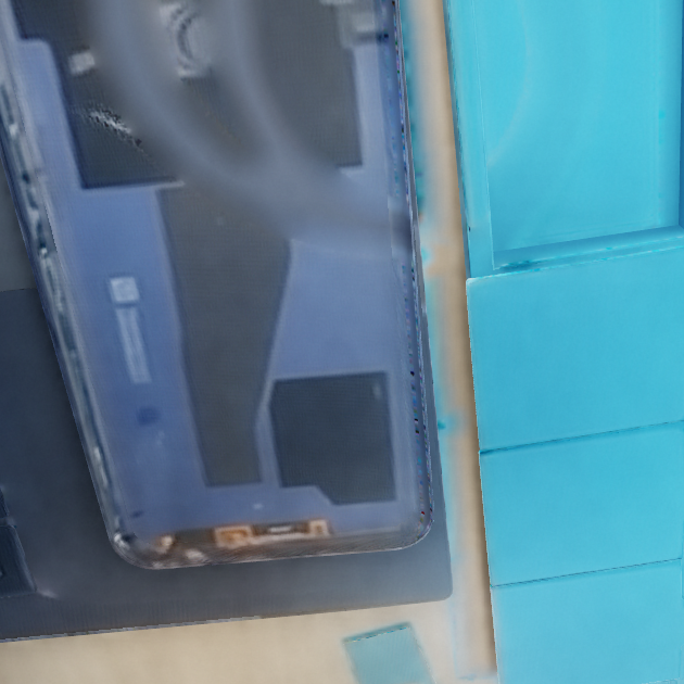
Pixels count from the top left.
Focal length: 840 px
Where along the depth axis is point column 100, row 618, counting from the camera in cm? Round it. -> 22 cm
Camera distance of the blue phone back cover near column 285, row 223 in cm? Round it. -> 17 cm
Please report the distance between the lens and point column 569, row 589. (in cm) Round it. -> 21 cm
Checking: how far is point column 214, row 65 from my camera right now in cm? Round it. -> 16 cm
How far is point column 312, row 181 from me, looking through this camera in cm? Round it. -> 17 cm
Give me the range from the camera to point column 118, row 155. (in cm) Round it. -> 16 cm
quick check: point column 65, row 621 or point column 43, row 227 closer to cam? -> Point column 43, row 227
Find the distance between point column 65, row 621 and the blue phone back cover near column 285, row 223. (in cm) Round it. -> 12 cm
